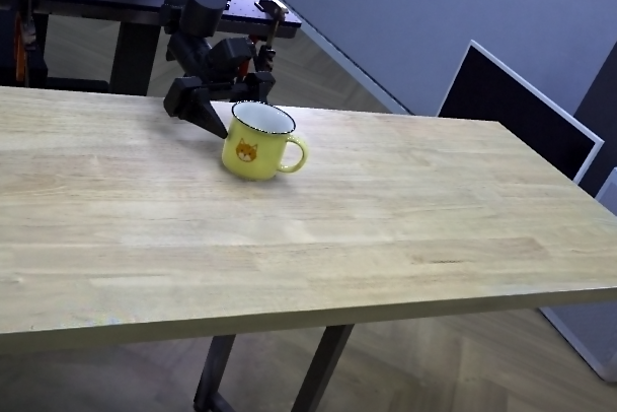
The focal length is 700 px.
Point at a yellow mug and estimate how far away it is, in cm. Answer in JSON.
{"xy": [254, 135], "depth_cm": 97.9}
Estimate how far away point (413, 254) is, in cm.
97.1
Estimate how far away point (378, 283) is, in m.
0.89
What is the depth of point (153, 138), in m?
1.05
